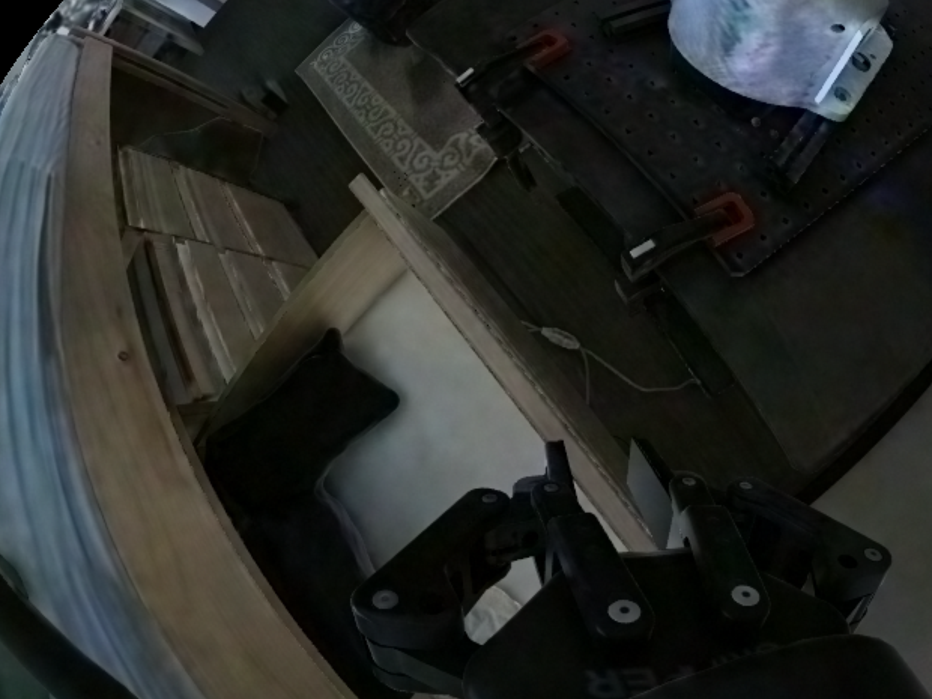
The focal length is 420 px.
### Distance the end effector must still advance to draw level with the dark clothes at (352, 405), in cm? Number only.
30.4

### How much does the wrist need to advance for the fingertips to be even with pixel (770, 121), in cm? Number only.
14.0

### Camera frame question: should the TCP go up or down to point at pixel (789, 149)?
up

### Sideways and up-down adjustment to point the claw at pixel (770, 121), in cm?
16.8 to the right, 21.6 up

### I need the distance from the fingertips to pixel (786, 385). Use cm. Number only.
20.0

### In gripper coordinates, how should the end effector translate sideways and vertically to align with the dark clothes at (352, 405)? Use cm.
23.5 to the left, 7.6 down

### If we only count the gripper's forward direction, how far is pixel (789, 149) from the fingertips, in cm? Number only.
10.8

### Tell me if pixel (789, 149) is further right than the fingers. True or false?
true

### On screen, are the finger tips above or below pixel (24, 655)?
above

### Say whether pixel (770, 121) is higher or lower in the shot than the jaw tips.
higher

